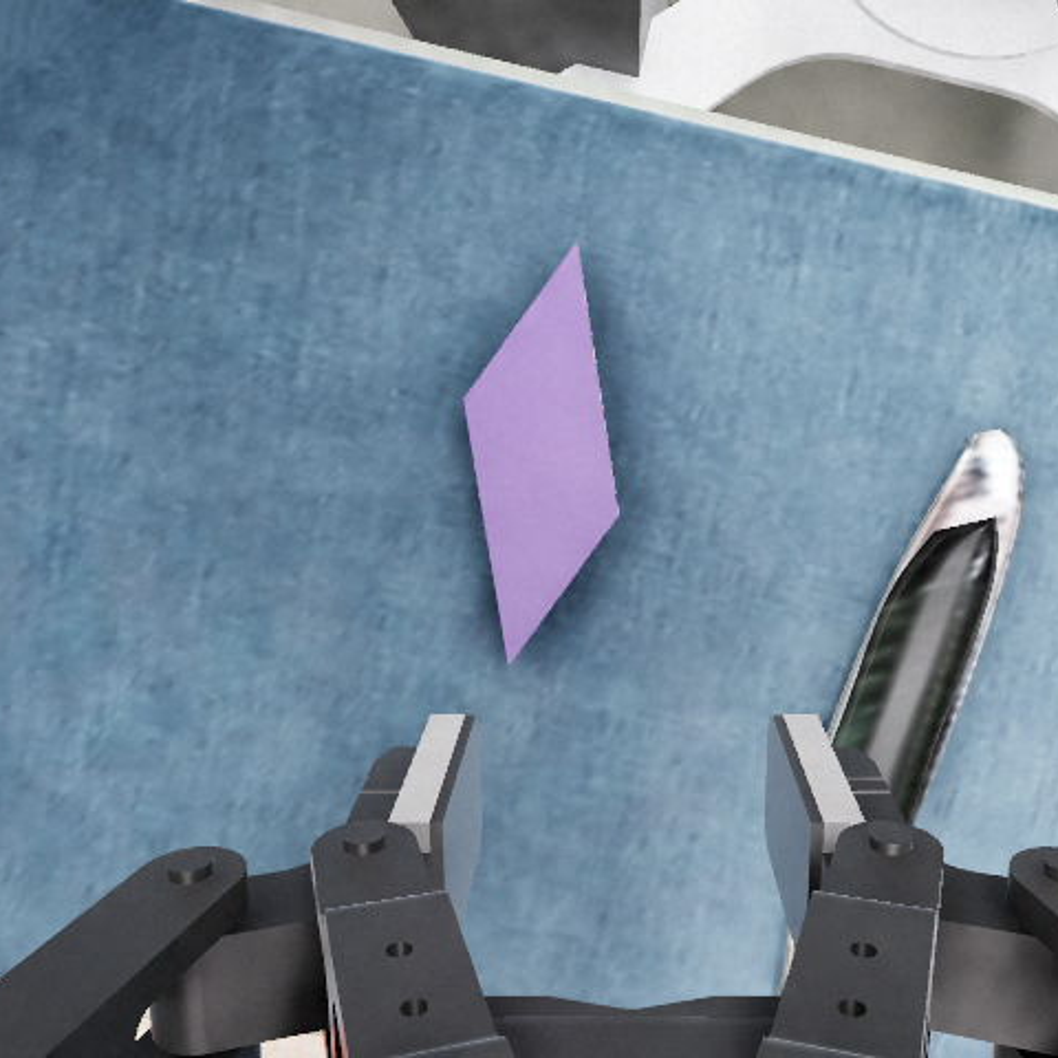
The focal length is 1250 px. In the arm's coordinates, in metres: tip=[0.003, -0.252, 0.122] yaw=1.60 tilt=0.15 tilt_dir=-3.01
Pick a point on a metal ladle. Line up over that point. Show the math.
Metal ladle: pixel (920, 629)
Going straight down, the gripper lands at: (624, 698)
Offset right in the picture: about 0.053 m
Offset up in the picture: about 0.015 m
Picture right, in the arm's axes = (cos(yaw), sin(yaw)) = (cos(1.60), sin(1.60)) = (-0.029, 1.000)
Picture up, in the arm's axes = (-sin(yaw), cos(yaw)) = (-1.000, -0.029)
Move = offset right * picture right + offset up * picture up = 0.053 * (-0.029, 1.000) + 0.015 * (-1.000, -0.029) = (-0.017, 0.053) m
Target = tip + move = (0.003, -0.252) + (-0.017, 0.053) = (-0.014, -0.199) m
Distance to move = sqrt((-0.017)^2 + 0.053^2) = 0.056 m
Lined up before the move (within 0.02 m)? 0.056 >= 0.02, so no
